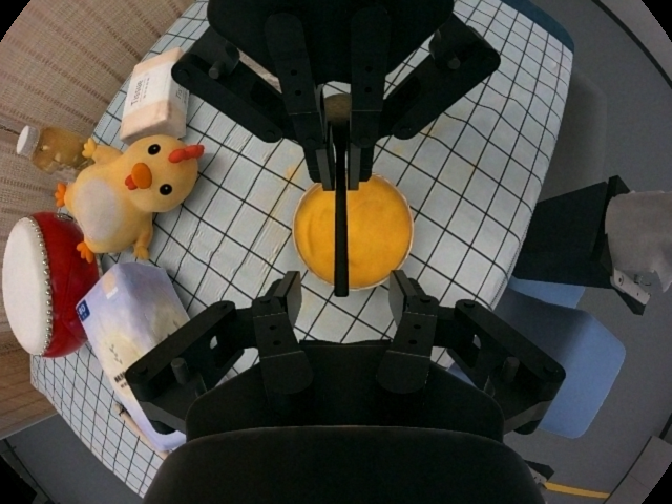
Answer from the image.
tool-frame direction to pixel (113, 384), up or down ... Down
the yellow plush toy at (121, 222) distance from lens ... 24.4 cm
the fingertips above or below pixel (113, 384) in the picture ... Above
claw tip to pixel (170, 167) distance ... 22.8 cm
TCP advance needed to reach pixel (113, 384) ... 1.0 cm
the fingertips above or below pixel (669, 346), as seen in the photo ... Above
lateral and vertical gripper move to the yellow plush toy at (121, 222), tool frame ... Left by 25.4 cm / up by 2.7 cm
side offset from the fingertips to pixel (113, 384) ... Left by 25.8 cm
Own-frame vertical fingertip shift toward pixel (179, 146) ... Up
